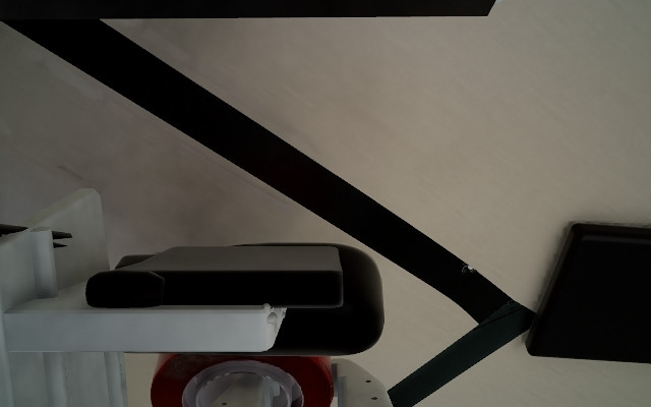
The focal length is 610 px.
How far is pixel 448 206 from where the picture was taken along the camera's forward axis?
204 mm

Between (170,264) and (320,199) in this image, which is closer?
(170,264)

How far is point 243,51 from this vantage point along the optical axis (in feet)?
0.570

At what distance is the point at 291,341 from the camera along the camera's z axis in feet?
0.427

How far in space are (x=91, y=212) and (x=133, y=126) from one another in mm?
83

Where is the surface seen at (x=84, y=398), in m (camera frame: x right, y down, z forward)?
(-0.043, 0.034, 0.108)

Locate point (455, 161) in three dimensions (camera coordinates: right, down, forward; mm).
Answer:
(41, -13, 194)

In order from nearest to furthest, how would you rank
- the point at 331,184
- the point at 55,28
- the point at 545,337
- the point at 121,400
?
the point at 121,400, the point at 55,28, the point at 331,184, the point at 545,337

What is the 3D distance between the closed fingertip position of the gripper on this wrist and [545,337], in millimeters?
89

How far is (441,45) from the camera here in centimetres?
17.2

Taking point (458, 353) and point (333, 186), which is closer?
point (333, 186)

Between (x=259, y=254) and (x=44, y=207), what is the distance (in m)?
0.128

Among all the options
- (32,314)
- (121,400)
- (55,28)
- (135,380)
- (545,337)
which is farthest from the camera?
(135,380)

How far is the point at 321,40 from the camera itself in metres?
0.171

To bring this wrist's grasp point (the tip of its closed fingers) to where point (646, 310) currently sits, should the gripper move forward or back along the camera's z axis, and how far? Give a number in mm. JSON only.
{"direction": "forward", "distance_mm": 20}

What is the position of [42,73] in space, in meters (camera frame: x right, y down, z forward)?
(-0.083, -0.038, 0.178)

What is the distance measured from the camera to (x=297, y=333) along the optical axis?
0.129 metres

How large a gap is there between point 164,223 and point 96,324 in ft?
0.433

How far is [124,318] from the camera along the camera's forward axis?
0.081 metres

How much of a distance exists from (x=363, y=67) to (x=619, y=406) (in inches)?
7.73

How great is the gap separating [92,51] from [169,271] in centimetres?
11.1

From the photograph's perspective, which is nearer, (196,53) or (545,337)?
(196,53)

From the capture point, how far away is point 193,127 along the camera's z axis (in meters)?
0.188

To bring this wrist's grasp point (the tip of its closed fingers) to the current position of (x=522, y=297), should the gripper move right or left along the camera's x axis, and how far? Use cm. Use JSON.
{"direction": "right", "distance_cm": 7.5}

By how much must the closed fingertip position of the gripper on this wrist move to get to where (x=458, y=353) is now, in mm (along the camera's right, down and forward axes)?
(55, 8, 47)

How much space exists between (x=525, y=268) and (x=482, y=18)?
0.096 m

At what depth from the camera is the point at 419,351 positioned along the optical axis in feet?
0.810
